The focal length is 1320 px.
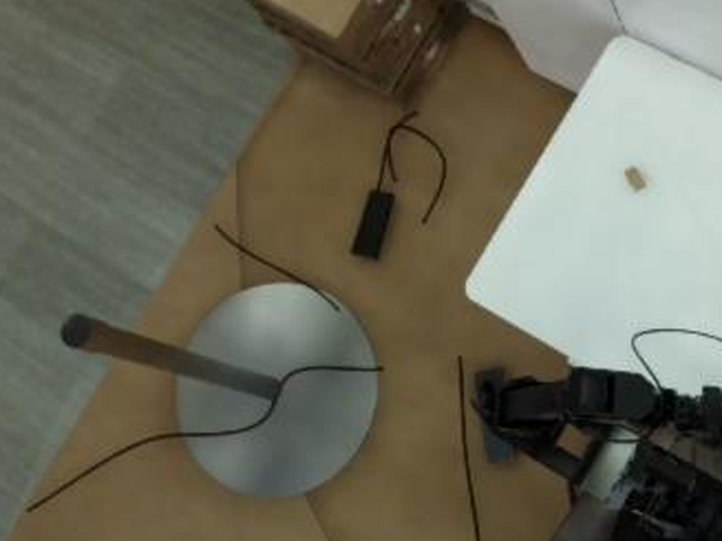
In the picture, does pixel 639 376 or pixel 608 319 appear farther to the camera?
pixel 608 319

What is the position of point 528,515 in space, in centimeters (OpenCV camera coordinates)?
(40.9, 59.7, 319.3)

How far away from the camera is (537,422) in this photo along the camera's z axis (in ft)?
7.385

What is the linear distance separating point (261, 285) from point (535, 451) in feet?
4.176

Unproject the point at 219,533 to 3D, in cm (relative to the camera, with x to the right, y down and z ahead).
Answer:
(-36.9, 68.6, 344.9)

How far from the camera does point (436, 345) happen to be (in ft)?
11.022

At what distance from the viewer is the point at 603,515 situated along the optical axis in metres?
2.898

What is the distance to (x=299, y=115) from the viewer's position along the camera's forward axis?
3621 mm

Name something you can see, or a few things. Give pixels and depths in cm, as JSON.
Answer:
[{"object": "power brick", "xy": [380, 208], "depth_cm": 344.8}]

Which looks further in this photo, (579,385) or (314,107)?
(314,107)

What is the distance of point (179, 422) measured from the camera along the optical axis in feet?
11.623

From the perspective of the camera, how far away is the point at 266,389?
336.3cm

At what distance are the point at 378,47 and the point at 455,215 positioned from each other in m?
0.496

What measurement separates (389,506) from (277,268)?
70.5cm

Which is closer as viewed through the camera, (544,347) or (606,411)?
(606,411)

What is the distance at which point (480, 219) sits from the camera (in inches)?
133.41

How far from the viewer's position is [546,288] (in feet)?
8.257

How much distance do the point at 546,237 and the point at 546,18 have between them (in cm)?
55.5
